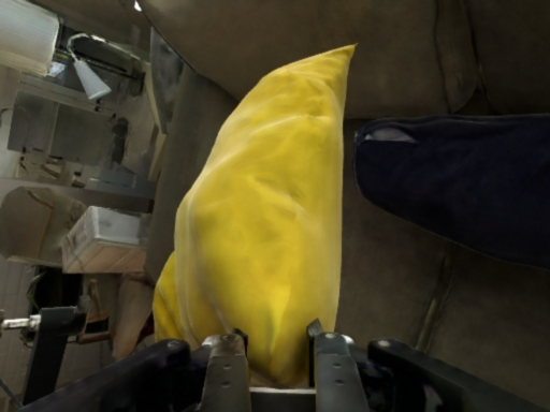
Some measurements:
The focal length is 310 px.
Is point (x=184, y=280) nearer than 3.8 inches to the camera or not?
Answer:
no
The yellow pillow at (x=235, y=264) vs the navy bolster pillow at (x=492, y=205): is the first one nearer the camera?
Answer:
yes
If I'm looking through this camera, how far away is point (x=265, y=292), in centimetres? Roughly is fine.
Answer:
approx. 13 centimetres
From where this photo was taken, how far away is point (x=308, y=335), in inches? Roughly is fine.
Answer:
approx. 5 inches
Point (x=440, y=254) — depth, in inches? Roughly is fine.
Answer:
approx. 26 inches
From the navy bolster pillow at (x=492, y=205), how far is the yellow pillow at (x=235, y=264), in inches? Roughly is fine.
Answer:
approx. 15 inches
